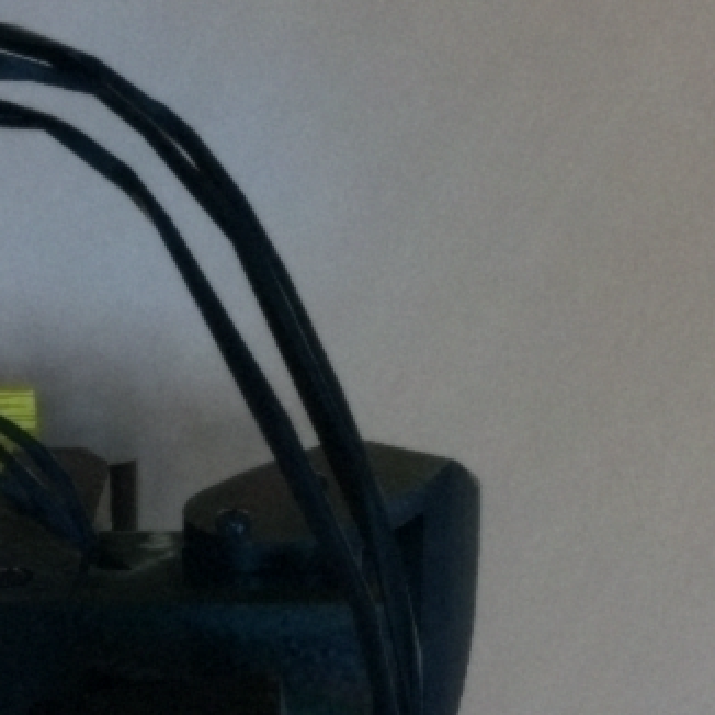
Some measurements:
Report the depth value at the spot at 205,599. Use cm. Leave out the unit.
10.8
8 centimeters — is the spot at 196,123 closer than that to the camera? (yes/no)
No.
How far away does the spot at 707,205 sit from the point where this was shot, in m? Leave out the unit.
0.224
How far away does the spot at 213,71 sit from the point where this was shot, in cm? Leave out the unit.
17.3
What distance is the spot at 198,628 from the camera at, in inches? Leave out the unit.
4.2
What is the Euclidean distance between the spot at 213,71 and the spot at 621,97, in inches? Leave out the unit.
2.7
